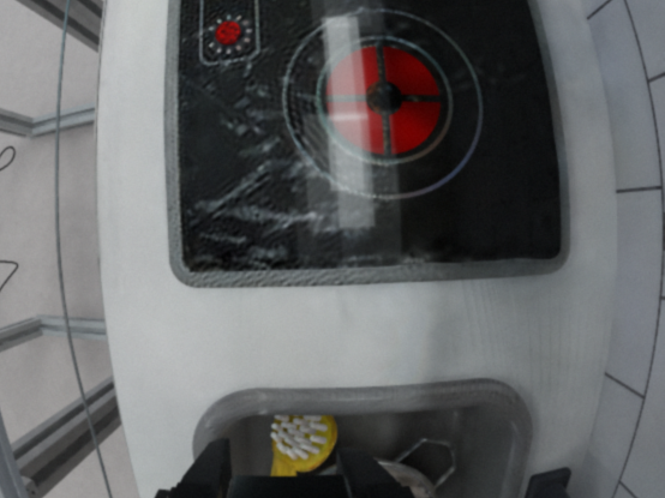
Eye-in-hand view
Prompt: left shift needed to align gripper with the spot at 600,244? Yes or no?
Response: No.

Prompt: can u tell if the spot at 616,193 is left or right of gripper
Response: Right.

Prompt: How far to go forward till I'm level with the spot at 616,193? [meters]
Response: 0.008 meters.

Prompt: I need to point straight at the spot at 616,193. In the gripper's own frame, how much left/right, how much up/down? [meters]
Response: Right: 0.171 meters and up: 0.115 meters.

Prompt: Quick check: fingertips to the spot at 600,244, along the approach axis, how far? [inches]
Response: 0.4 inches.

